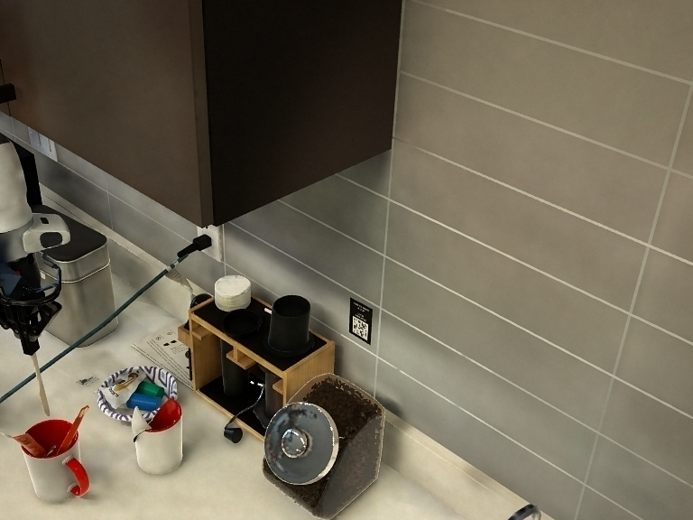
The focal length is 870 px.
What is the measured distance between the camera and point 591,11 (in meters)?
0.983

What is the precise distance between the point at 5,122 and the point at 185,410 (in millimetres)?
986

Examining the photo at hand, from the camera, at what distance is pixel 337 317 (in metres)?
1.533

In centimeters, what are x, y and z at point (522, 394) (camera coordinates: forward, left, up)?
(128.8, -26.2, -19.9)

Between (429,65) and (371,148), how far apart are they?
0.146 metres

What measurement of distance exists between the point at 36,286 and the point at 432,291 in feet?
1.942

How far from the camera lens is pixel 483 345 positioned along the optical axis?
1307 mm

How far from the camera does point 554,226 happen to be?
1132mm

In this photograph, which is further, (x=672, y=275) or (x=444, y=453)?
(x=444, y=453)

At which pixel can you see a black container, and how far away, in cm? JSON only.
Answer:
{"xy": [277, 341], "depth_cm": 148.7}

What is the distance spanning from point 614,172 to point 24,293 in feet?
2.767

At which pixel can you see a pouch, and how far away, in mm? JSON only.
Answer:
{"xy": [124, 385], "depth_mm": 1639}

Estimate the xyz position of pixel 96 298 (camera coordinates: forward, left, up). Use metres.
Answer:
(1.771, 0.511, -0.078)

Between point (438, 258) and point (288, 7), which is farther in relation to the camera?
point (438, 258)

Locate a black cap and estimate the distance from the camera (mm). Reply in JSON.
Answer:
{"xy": [237, 321], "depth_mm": 1564}

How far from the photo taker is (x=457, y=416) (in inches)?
55.53

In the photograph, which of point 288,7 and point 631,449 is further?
point 631,449

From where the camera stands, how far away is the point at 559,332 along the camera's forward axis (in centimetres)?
119.5

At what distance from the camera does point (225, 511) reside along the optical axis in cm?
145.4

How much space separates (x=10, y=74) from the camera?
4.167 ft
